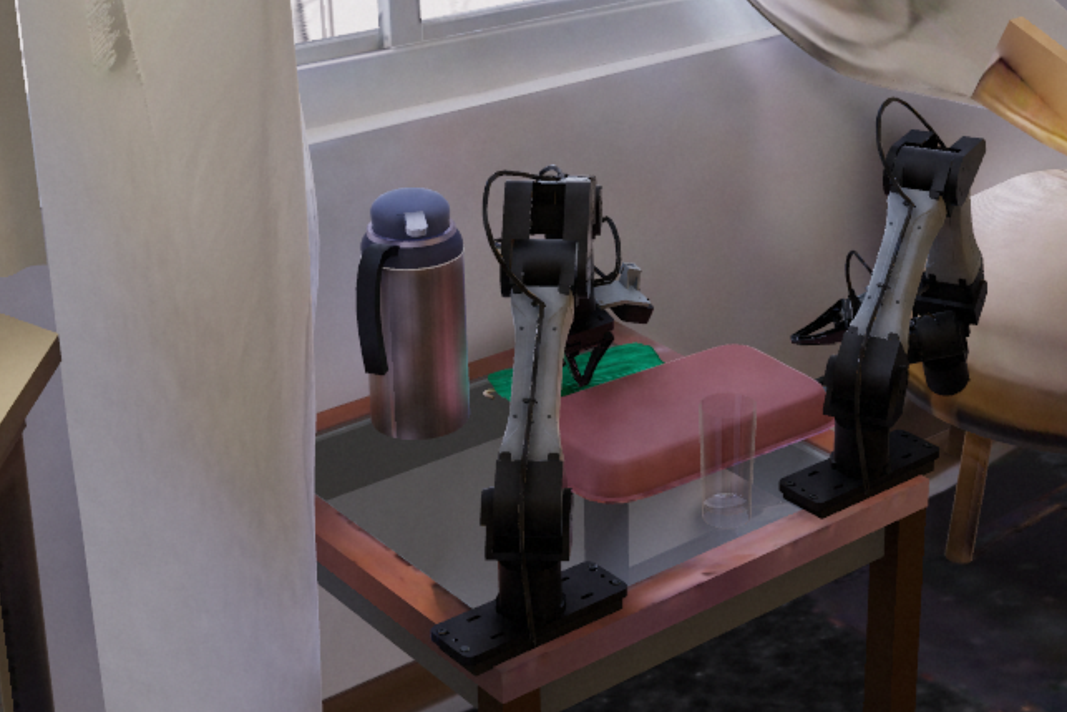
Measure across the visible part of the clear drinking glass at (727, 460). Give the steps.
Actual span ≈ 14.9 cm
Endpoints: (727, 392), (727, 529)
Span in pixels = 529 - 392 = 137 px
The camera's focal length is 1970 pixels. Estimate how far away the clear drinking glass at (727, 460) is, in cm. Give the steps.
Distance from the camera = focal length * actual span / span in pixels = 1970 * 14.9 / 137 = 214.3 cm
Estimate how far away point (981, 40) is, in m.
2.856
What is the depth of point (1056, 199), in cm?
280.4
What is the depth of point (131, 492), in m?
2.029
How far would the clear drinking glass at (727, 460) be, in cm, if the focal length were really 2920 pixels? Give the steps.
Distance from the camera = focal length * actual span / span in pixels = 2920 * 14.9 / 137 = 317.6 cm
